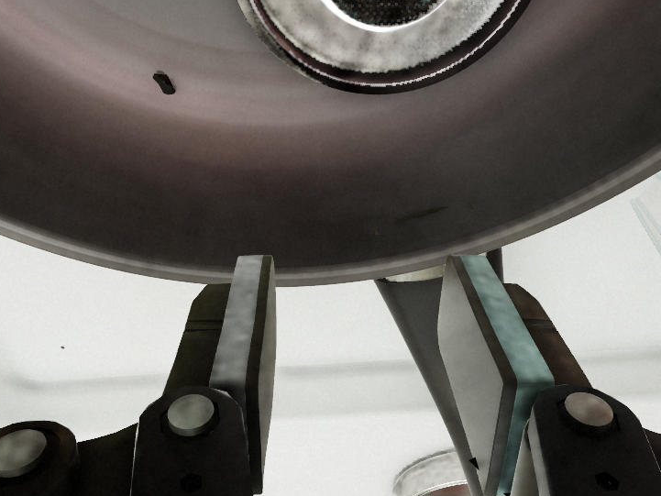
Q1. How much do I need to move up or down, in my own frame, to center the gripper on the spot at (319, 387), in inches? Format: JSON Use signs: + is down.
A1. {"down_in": 5.6}

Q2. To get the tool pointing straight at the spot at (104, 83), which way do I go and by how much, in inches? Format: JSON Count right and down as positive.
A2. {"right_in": -3.1, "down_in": -0.7}

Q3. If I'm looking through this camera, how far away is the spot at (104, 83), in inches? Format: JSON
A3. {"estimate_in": 8.0}

